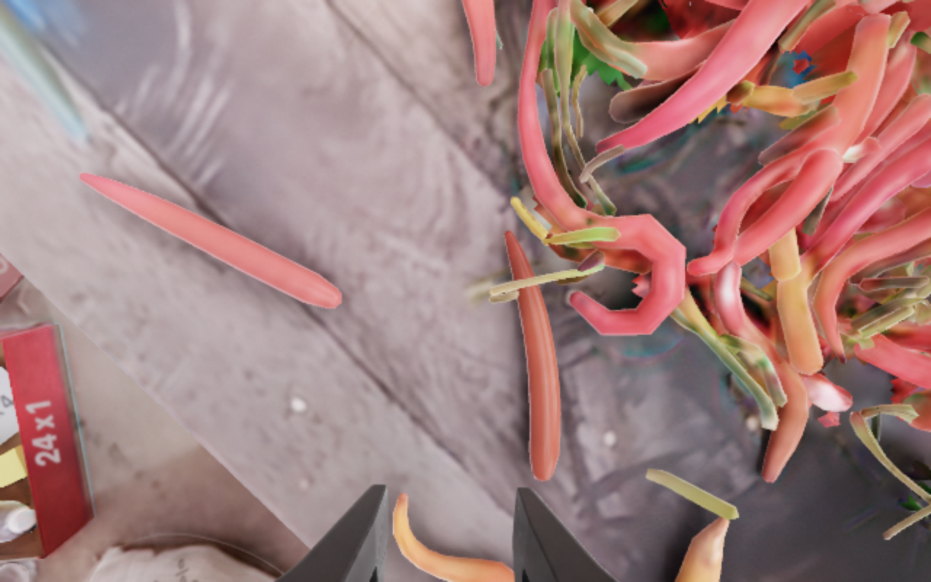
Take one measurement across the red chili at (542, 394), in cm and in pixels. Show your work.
Physical span ~ 5.2 cm
Edges: (533, 285), (549, 478)
Apparent span = sqrt((549 - 533)**2 + (478 - 285)**2) = 194 px
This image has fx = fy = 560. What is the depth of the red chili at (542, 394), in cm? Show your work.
Depth = focal length * physical span / apparent span = 560 * 5.2 / 194 = 15.0 cm
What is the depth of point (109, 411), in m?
0.892
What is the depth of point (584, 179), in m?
0.138
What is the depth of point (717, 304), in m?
0.147
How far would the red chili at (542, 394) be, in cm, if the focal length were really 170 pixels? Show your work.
Depth = focal length * physical span / apparent span = 170 * 5.2 / 194 = 4.6 cm
